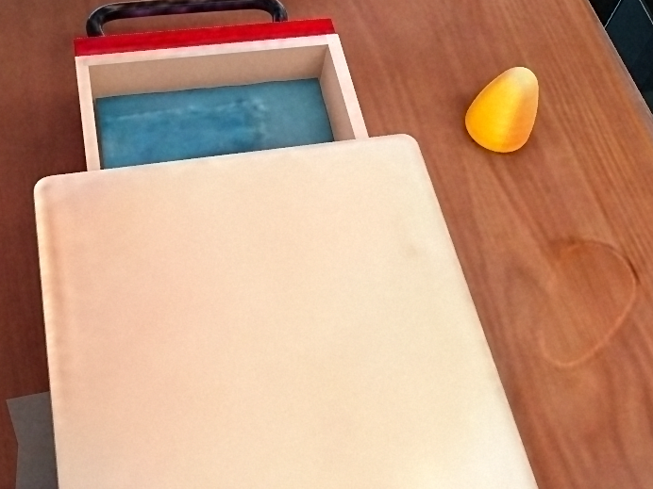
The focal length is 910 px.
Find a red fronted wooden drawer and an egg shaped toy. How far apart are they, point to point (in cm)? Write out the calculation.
Red fronted wooden drawer: pixel (169, 71), depth ~ 38.2 cm
Egg shaped toy: pixel (501, 109), depth ~ 45.3 cm
Gap in the image plane ~ 15.6 cm
Depth gap = 45.3 - 38.2 = 7.1 cm
Distance = sqrt(gap in the image plane**2 + depth gap**2) = sqrt(15.6**2 + 7.1**2) = 17.1 cm
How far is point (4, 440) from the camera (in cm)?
37.0
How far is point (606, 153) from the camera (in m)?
0.48
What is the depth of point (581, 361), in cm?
41.8
